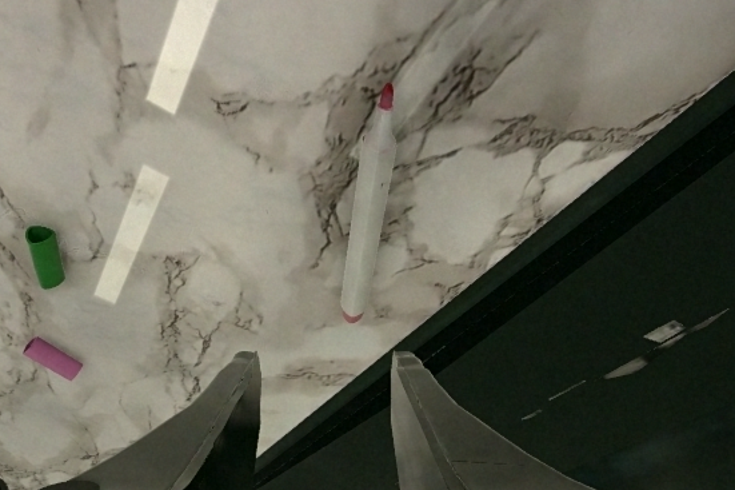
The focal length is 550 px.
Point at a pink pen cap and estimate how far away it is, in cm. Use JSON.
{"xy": [70, 370], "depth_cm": 32.1}
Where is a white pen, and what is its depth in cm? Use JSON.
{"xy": [362, 265], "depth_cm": 22.5}
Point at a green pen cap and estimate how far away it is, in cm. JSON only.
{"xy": [46, 255], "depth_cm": 25.0}
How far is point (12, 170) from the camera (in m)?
0.229
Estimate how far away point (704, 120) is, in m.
0.189
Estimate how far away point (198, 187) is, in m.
0.223
